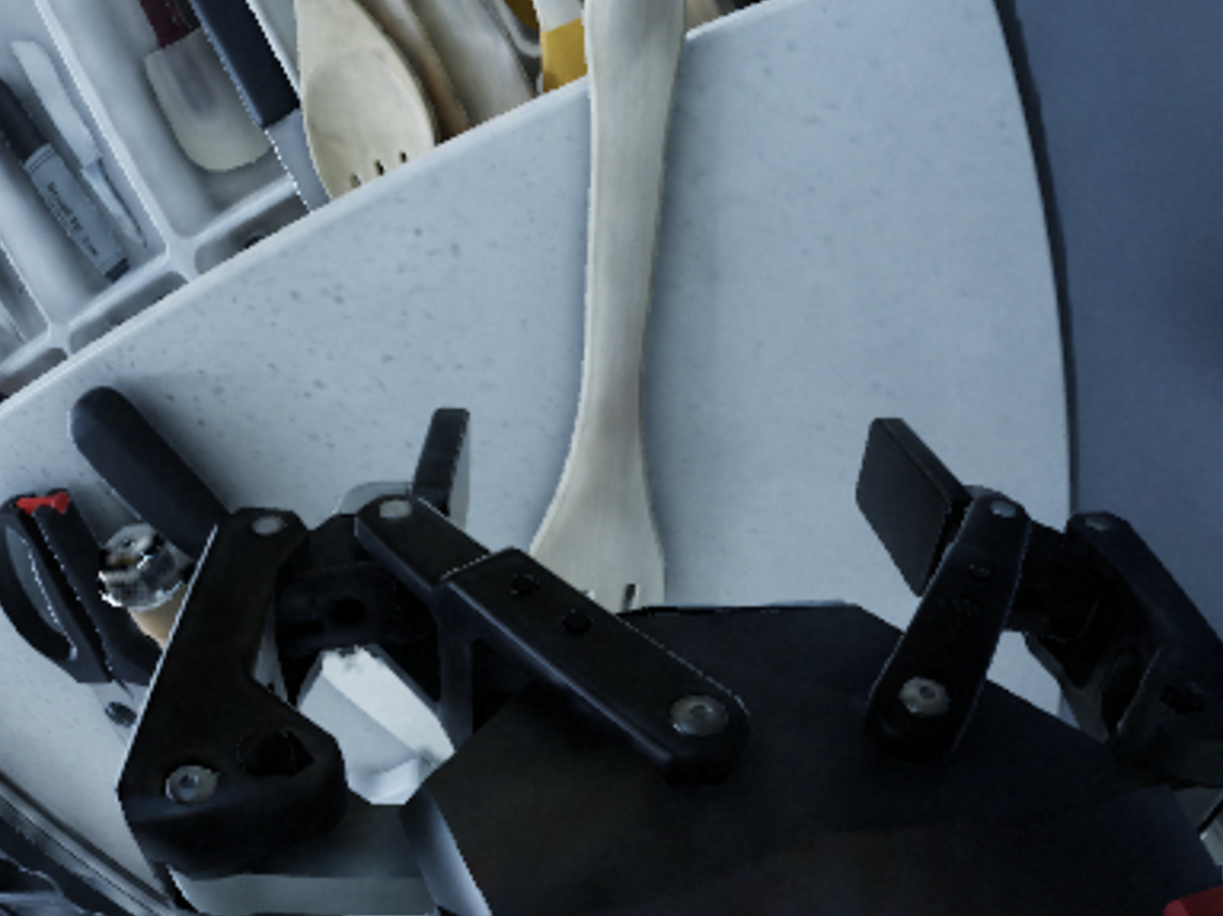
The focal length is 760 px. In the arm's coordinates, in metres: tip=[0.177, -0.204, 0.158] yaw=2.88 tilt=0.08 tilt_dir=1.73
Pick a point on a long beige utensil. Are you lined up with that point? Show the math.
Long beige utensil: at (601, 537)
Going straight down, the gripper lands at: (622, 305)
Gap right in the picture ~ -0.001 m
Gap up in the picture ~ -0.090 m
Picture right, in the arm's axes = (cos(yaw), sin(yaw)) = (cos(2.88), sin(2.88)) = (-0.966, 0.259)
Picture up, in the arm's axes = (-sin(yaw), cos(yaw)) = (-0.259, -0.966)
Move = gap right * picture right + gap up * picture up = -0.001 * (-0.966, 0.259) + (-0.090) * (-0.259, -0.966) = (0.024, 0.087) m
Target = tip + move = (0.177, -0.204) + (0.024, 0.087) = (0.201, -0.117) m
Distance to move = sqrt(0.024**2 + 0.087**2) = 0.090 m
Lined up (within 0.02 m)? 0.090 >= 0.02, so no
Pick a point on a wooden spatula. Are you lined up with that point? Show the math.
Wooden spatula: at (387, 1)
Going straight down, the gripper lands at: (622, 305)
Gap right in the picture ~ -0.090 m
Gap up in the picture ~ 0.096 m
Picture right, in the arm's axes = (cos(yaw), sin(yaw)) = (cos(2.88), sin(2.88)) = (-0.966, 0.259)
Picture up, in the arm's axes = (-sin(yaw), cos(yaw)) = (-0.259, -0.966)
Move = gap right * picture right + gap up * picture up = -0.090 * (-0.966, 0.259) + 0.096 * (-0.259, -0.966) = (0.062, -0.116) m
Target = tip + move = (0.177, -0.204) + (0.062, -0.116) = (0.239, -0.320) m
Distance to move = sqrt(0.062**2 + (-0.116)**2) = 0.132 m
Lined up (within 0.02 m)? 0.132 >= 0.02, so no
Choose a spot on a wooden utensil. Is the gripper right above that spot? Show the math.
Wooden utensil: at (333, 36)
Going straight down, the gripper lands at: (622, 305)
Gap right in the picture ~ -0.113 m
Gap up in the picture ~ 0.082 m
Picture right, in the arm's axes = (cos(yaw), sin(yaw)) = (cos(2.88), sin(2.88)) = (-0.966, 0.259)
Picture up, in the arm's axes = (-sin(yaw), cos(yaw)) = (-0.259, -0.966)
Move = gap right * picture right + gap up * picture up = -0.113 * (-0.966, 0.259) + 0.082 * (-0.259, -0.966) = (0.088, -0.108) m
Target = tip + move = (0.177, -0.204) + (0.088, -0.108) = (0.265, -0.312) m
Distance to move = sqrt(0.088**2 + (-0.108)**2) = 0.139 m
Lined up (within 0.02 m)? 0.139 >= 0.02, so no
